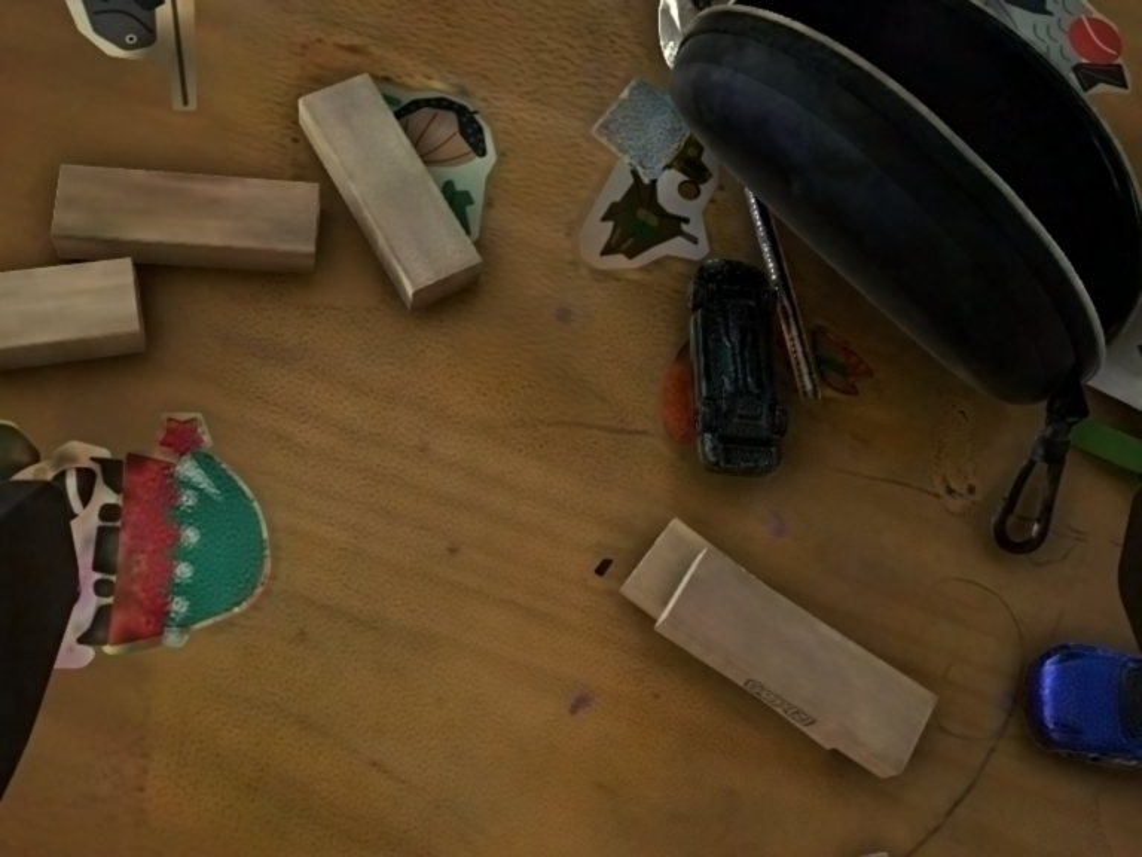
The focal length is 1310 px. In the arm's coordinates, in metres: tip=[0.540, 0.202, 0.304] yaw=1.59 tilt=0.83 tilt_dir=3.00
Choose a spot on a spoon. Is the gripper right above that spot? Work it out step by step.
Spoon: pixel (800, 350)
Going straight down, the gripper lands at: (417, 817)
Gap right in the picture ~ 0.116 m
Gap up in the picture ~ 0.143 m
Picture right, in the arm's axes = (cos(yaw), sin(yaw)) = (cos(1.59), sin(1.59)) = (-0.019, 1.000)
Picture up, in the arm's axes = (-sin(yaw), cos(yaw)) = (-1.000, -0.019)
Move = gap right * picture right + gap up * picture up = 0.116 * (-0.019, 1.000) + 0.143 * (-1.000, -0.019) = (-0.145, 0.113) m
Goal = tip + move = (0.540, 0.202) + (-0.145, 0.113) = (0.395, 0.315) m
Length of the move = sqrt((-0.145)**2 + 0.113**2) = 0.184 m
Lined up (within 0.02 m)? 0.184 >= 0.02, so no
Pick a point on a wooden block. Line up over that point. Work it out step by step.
Wooden block: pixel (344, 133)
Going straight down, the gripper lands at: (417, 817)
Gap right in the picture ~ -0.031 m
Gap up in the picture ~ 0.203 m
Picture right, in the arm's axes = (cos(yaw), sin(yaw)) = (cos(1.59), sin(1.59)) = (-0.019, 1.000)
Picture up, in the arm's axes = (-sin(yaw), cos(yaw)) = (-1.000, -0.019)
Move = gap right * picture right + gap up * picture up = -0.031 * (-0.019, 1.000) + 0.203 * (-1.000, -0.019) = (-0.202, -0.035) m
Goal = tip + move = (0.540, 0.202) + (-0.202, -0.035) = (0.338, 0.167) m
Length of the move = sqrt((-0.202)**2 + (-0.035)**2) = 0.205 m
Lined up before moving (within 0.02 m)? 0.205 >= 0.02, so no
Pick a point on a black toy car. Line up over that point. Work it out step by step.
Black toy car: pixel (724, 365)
Going straight down, the gripper lands at: (417, 817)
Gap right in the picture ~ 0.087 m
Gap up in the picture ~ 0.130 m
Picture right, in the arm's axes = (cos(yaw), sin(yaw)) = (cos(1.59), sin(1.59)) = (-0.019, 1.000)
Picture up, in the arm's axes = (-sin(yaw), cos(yaw)) = (-1.000, -0.019)
Move = gap right * picture right + gap up * picture up = 0.087 * (-0.019, 1.000) + 0.130 * (-1.000, -0.019) = (-0.132, 0.085) m
Goal = tip + move = (0.540, 0.202) + (-0.132, 0.085) = (0.408, 0.287) m
Length of the move = sqrt((-0.132)**2 + 0.085**2) = 0.157 m
Lined up before moving (within 0.02 m)? 0.157 >= 0.02, so no
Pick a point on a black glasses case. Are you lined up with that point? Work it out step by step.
Black glasses case: pixel (994, 142)
Going straight down, the gripper lands at: (417, 817)
Gap right in the picture ~ 0.181 m
Gap up in the picture ~ 0.216 m
Picture right, in the arm's axes = (cos(yaw), sin(yaw)) = (cos(1.59), sin(1.59)) = (-0.019, 1.000)
Picture up, in the arm's axes = (-sin(yaw), cos(yaw)) = (-1.000, -0.019)
Move = gap right * picture right + gap up * picture up = 0.181 * (-0.019, 1.000) + 0.216 * (-1.000, -0.019) = (-0.219, 0.177) m
Goal = tip + move = (0.540, 0.202) + (-0.219, 0.177) = (0.321, 0.379) m
Length of the move = sqrt((-0.219)**2 + 0.177**2) = 0.282 m
Lined up (within 0.02 m)? 0.282 >= 0.02, so no
